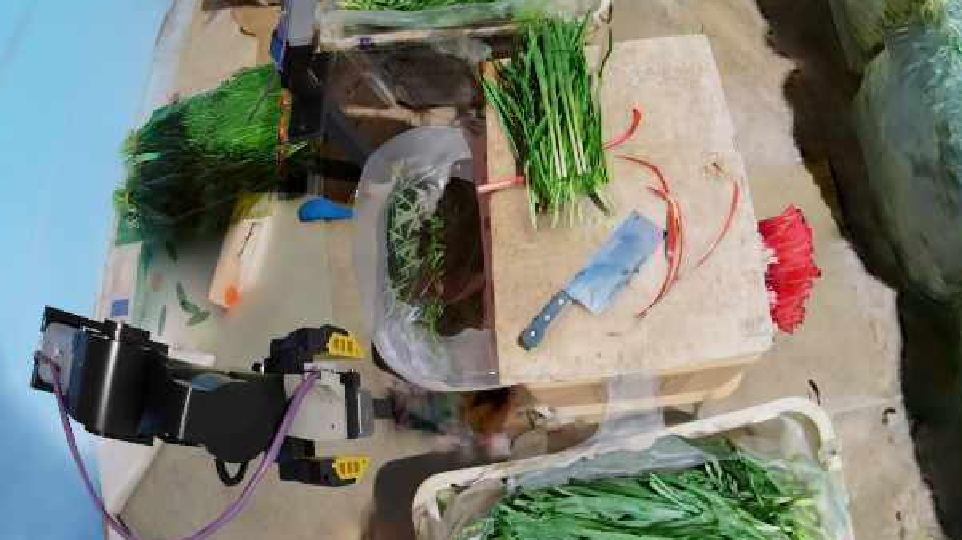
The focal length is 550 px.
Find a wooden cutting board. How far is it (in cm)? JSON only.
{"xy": [702, 317], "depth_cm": 79.7}
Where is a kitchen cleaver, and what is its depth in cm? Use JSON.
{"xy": [636, 253], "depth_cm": 83.7}
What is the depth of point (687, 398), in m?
1.12
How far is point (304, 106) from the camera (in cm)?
98.5
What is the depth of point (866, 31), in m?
1.10
